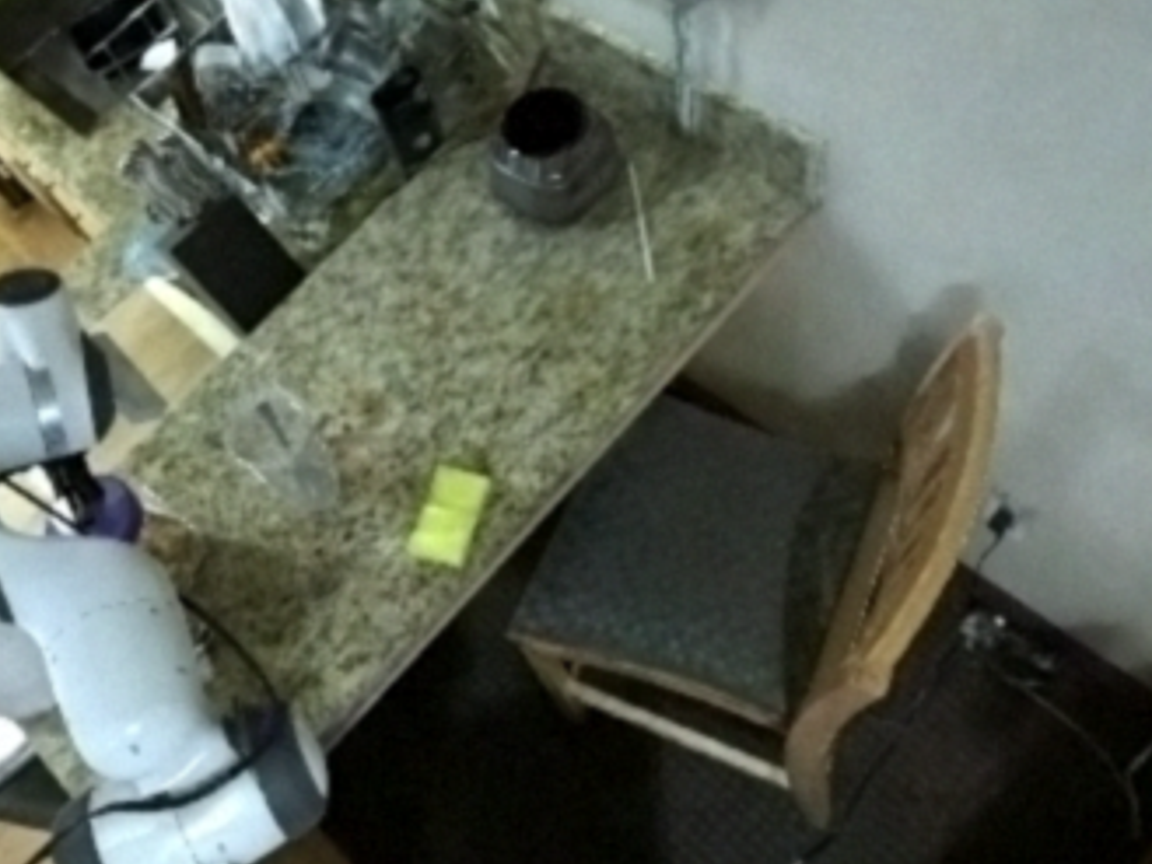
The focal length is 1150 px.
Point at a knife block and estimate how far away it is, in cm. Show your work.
Location: (222, 274)
Opposite edges: (195, 293), (269, 228)
Apparent size = √((269 − 195)² + (293 − 228)²) = 98 px
Physical size ≈ 14.2 cm
Distance = focal length × physical size / apparent size = 1150 × 14.2 / 98 = 166.6 cm
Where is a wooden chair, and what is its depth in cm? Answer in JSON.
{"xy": [733, 610], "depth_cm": 161.6}
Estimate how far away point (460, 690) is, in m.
2.29
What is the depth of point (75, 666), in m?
0.85
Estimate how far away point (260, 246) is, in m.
1.66
